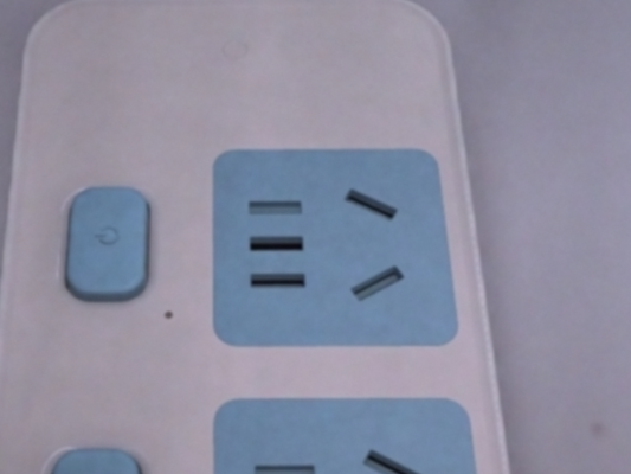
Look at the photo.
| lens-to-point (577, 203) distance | 22.2 centimetres. |
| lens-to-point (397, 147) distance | 18.9 centimetres. |
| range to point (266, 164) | 18.6 centimetres. |
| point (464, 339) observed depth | 17.2 centimetres. |
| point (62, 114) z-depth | 18.9 centimetres. |
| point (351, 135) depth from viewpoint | 19.0 centimetres. |
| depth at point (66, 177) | 18.2 centimetres. |
